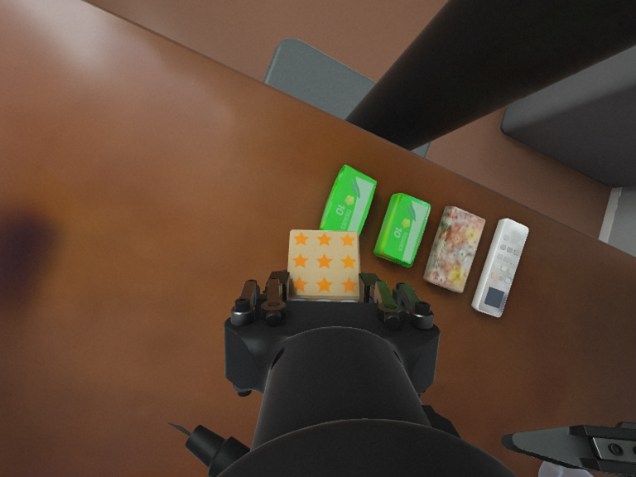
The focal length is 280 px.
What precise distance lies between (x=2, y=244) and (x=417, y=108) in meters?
0.46

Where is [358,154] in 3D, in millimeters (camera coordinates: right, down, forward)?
(50, -103, 336)

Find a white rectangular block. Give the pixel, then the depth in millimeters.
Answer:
(508, 248), 374 millimeters

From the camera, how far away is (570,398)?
43.4 cm

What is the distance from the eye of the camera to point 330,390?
0.207 feet

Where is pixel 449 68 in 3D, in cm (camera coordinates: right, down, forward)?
(13.2, -17.1, 27.8)

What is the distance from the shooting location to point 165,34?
94.9 cm

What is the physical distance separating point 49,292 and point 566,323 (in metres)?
0.67

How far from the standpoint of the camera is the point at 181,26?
3.150ft

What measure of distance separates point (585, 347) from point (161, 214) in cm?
63.6

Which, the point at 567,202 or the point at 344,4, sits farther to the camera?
the point at 567,202

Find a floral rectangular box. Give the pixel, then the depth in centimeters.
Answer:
(439, 270), 34.8 centimeters

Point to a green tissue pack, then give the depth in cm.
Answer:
[401, 238], 33.2 cm

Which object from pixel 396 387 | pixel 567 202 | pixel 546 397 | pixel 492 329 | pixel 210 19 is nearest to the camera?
pixel 396 387

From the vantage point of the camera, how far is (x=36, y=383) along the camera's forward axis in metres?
0.27

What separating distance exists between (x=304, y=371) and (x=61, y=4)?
400 mm

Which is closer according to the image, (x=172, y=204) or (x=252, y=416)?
(x=172, y=204)

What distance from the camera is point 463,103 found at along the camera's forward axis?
300 mm

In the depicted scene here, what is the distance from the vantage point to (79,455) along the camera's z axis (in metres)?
0.28

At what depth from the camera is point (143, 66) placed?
0.28m
